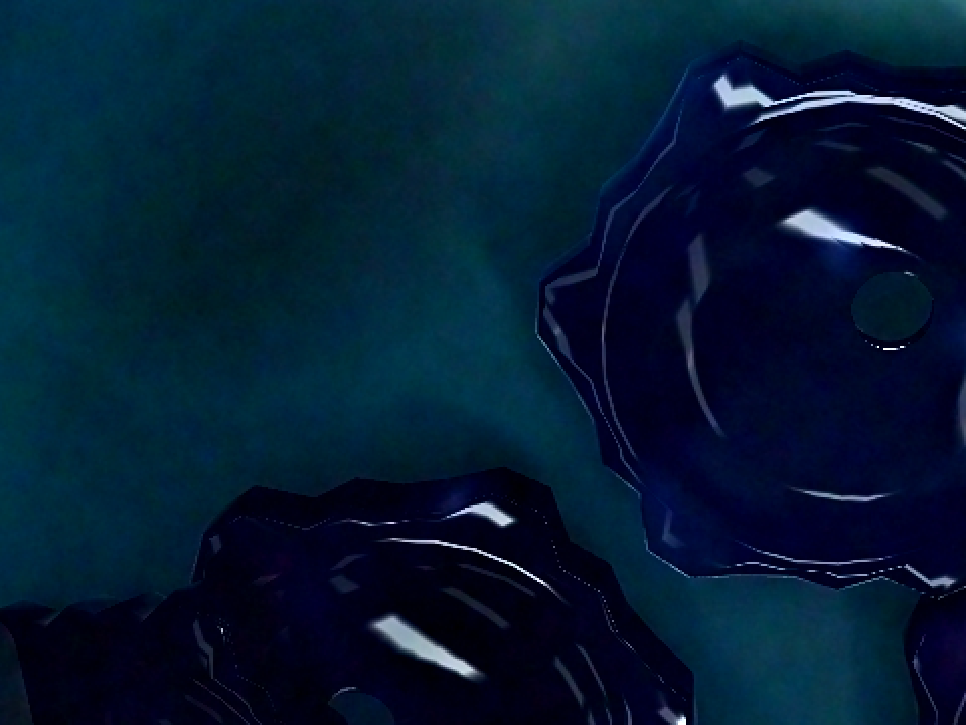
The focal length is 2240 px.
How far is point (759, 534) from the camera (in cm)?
18.2
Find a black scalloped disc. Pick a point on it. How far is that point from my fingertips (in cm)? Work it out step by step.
Where the fingertips would meet: pixel (675, 715), depth ≈ 9.6 cm
Black scalloped disc: pixel (715, 375), depth ≈ 17.4 cm
Ahead = object depth − fingertip depth = 17.4 − 9.6 = 7.8 cm
Right of the fingertips ≈ -0.2 cm
Down from the fingertips ≈ -1.2 cm
Total distance = √(ahead² + right² + down²) = √(7.8² + (-0.2)² + (-1.2)²) = 7.9 cm
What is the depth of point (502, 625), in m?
0.182
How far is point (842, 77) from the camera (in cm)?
17.3
